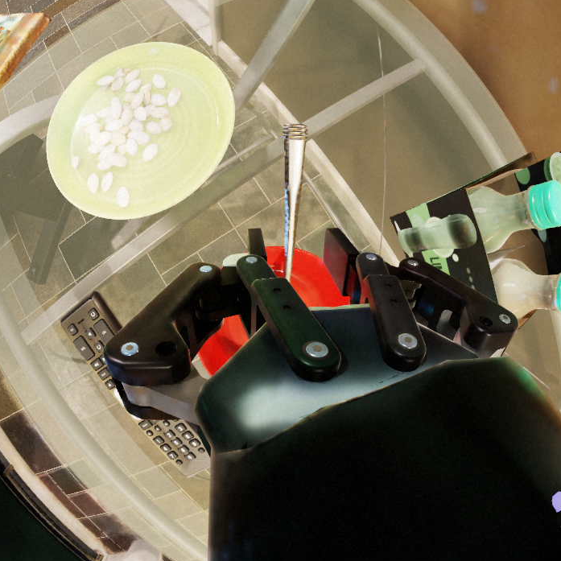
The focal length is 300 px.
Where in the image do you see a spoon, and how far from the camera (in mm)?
(294, 131), 174 mm

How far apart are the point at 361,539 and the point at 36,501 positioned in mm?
1907

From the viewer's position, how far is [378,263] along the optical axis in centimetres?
12.2

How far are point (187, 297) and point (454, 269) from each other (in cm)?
20.5

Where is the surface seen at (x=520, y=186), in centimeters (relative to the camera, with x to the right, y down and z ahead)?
(18.2, -6.2, 17.1)

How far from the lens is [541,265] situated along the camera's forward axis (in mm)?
175

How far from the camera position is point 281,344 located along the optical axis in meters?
0.078

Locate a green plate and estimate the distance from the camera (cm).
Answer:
(208,92), 24.5 cm

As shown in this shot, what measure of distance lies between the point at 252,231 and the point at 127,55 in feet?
0.828

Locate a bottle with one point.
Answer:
[491, 208]

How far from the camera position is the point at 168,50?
0.736 ft

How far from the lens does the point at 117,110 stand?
0.226m

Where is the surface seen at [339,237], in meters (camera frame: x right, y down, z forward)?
(0.030, -0.021, 0.151)

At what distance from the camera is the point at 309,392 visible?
6.8 cm

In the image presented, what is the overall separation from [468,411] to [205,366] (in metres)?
0.196

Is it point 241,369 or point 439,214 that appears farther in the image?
point 439,214

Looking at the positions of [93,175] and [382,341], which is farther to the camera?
[93,175]

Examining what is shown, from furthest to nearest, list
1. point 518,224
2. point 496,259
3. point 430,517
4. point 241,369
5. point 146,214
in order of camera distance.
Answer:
1. point 146,214
2. point 496,259
3. point 518,224
4. point 241,369
5. point 430,517

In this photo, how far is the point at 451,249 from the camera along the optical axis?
20.7 centimetres

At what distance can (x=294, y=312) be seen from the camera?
3.32 inches
